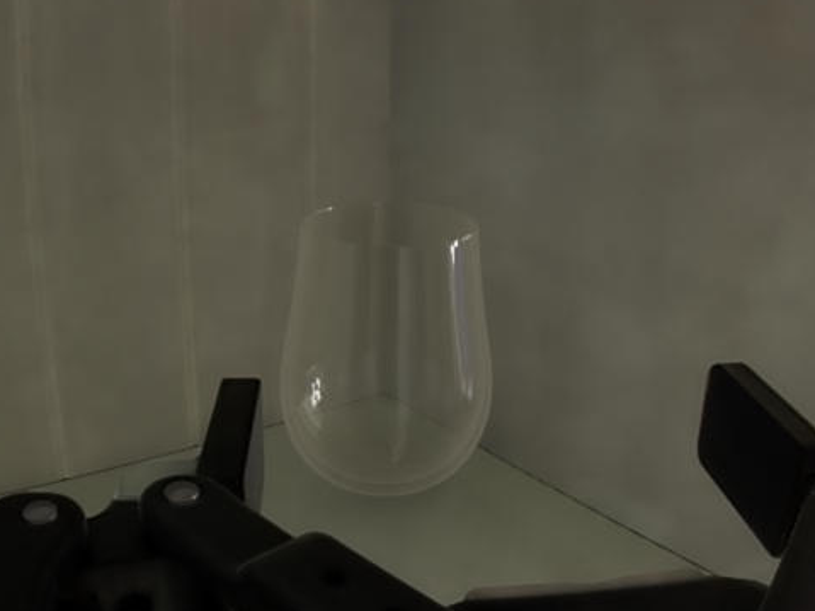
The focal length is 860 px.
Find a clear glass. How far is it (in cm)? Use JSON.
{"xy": [381, 278], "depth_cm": 30.8}
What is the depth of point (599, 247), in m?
0.312
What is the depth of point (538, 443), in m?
0.349
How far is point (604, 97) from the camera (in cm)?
30.2
